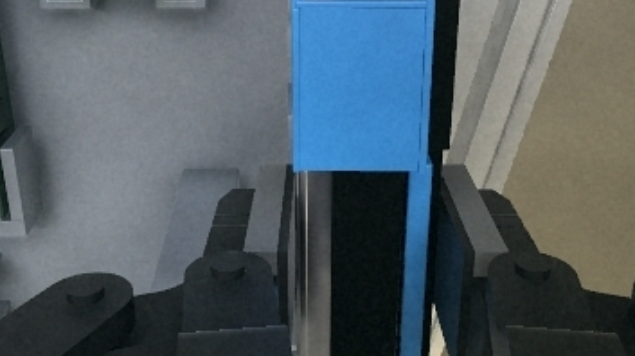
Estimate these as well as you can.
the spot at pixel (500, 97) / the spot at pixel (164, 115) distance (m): 0.141
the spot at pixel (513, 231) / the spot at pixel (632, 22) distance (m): 1.146
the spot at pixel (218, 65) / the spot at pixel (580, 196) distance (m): 1.084
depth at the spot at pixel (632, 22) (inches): 45.6
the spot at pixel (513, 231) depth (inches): 5.1
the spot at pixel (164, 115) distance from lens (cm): 31.7
